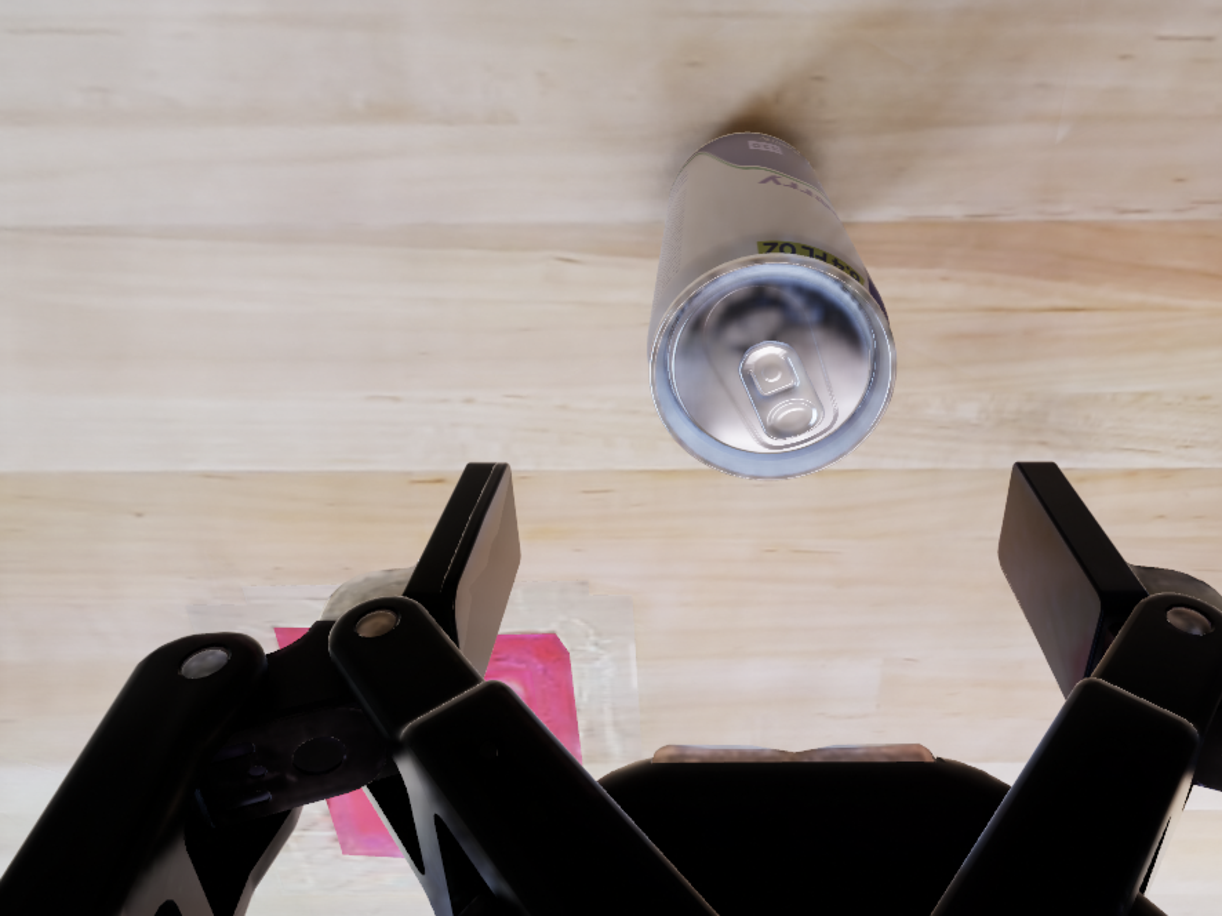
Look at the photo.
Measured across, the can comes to 48 mm.
